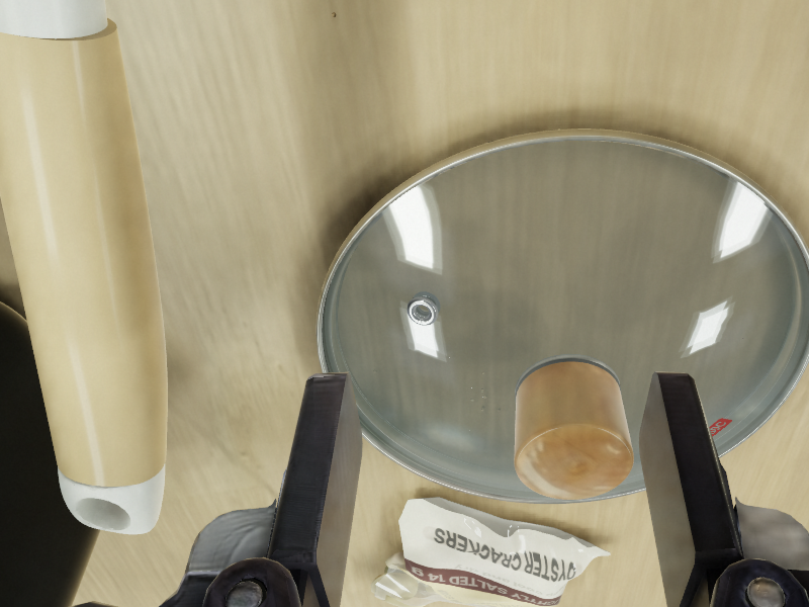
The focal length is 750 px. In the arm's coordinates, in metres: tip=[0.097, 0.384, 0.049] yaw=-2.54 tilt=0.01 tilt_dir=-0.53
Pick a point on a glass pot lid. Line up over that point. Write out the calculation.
Glass pot lid: pixel (564, 262)
Where the gripper would land: (495, 154)
Gap right in the image ≈ 0.020 m
Gap up in the image ≈ -0.029 m
Image right, in the arm's axes = (cos(yaw), sin(yaw)) = (cos(-2.54), sin(-2.54)) = (-0.824, -0.566)
Image up, in the arm's axes = (-sin(yaw), cos(yaw)) = (0.566, -0.824)
Move = gap right × image right + gap up × image up = 0.020 × (-0.824, -0.566) + (-0.029) × (0.566, -0.824) = (-0.033, 0.013) m
Goal = tip + move = (0.097, 0.384) + (-0.033, 0.013) = (0.064, 0.397) m
Length of the move = √((-0.033)² + 0.013²) = 0.035 m
Lined up before moving (within 0.02 m)? 0.035 ≥ 0.02, so no
